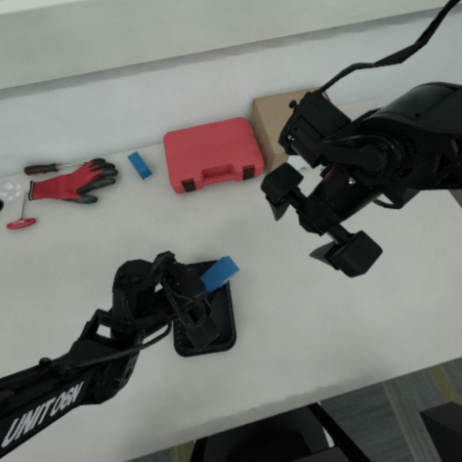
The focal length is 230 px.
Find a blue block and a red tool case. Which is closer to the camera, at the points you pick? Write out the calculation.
Blue block: at (219, 276), depth ≈ 47.0 cm
Red tool case: at (222, 141), depth ≈ 70.3 cm
Comparison: 47.0 < 70.3
Closer to the camera: blue block
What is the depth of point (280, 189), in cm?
32.9
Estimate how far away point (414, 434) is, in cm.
101.9
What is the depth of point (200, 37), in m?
0.49
